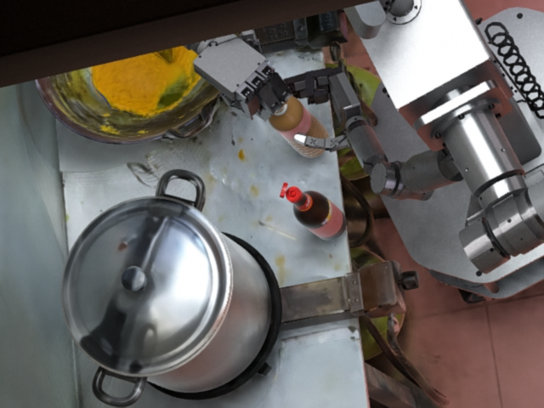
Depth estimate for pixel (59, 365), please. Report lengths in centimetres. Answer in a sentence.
It's about 393 cm away.

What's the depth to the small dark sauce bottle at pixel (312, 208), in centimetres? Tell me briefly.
About 370 cm from the camera.

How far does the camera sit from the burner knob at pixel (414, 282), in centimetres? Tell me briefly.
Roughly 373 cm.

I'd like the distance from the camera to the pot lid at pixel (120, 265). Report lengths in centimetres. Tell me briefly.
Maybe 353 cm.

